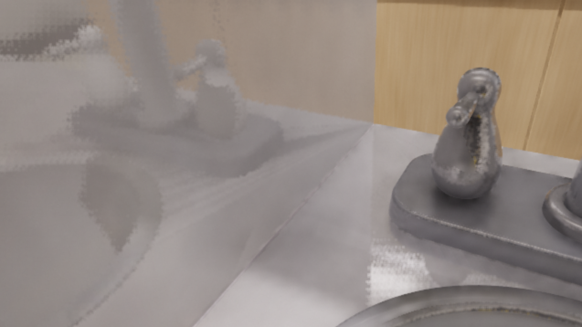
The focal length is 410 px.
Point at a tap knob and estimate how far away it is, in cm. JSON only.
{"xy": [454, 163], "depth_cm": 16.2}
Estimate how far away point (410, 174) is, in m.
0.192
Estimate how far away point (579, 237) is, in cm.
14.8
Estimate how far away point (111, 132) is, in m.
0.097
